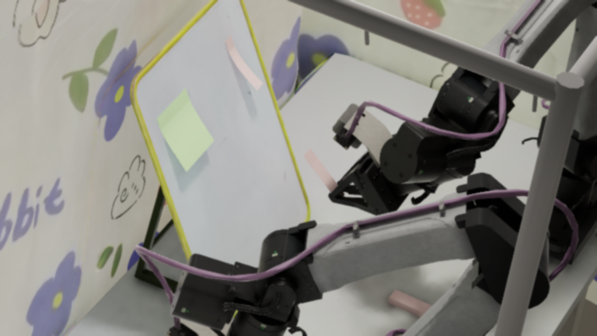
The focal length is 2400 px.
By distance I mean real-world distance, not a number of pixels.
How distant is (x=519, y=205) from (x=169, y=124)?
510 mm

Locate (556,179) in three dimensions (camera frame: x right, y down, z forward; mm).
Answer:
(217, 9, 2019)

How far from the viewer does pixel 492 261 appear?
2.496 m

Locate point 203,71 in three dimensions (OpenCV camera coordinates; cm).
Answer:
(-11.7, -11.8, 293.6)

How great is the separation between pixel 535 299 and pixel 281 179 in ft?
2.101

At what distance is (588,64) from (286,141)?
3.703 ft

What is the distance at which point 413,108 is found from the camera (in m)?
3.415

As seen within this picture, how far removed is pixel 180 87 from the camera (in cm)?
289.0

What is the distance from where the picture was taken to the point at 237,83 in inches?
118.24

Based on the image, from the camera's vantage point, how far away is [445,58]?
200.4 cm

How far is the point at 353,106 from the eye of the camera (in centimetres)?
298.9

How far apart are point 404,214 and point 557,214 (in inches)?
27.61

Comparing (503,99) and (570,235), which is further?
(570,235)

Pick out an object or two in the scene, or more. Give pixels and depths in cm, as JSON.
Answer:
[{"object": "black whiteboard stand", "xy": [161, 201], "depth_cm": 294.8}, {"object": "green sticky note", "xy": [193, 141], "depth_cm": 289.3}, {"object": "pink sticky note", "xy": [321, 169], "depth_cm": 304.0}]

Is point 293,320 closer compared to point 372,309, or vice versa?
point 293,320

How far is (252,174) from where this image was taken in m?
3.025

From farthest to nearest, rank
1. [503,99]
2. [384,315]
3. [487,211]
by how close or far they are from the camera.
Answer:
[384,315]
[503,99]
[487,211]

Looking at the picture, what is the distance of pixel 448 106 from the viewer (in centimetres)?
289.7
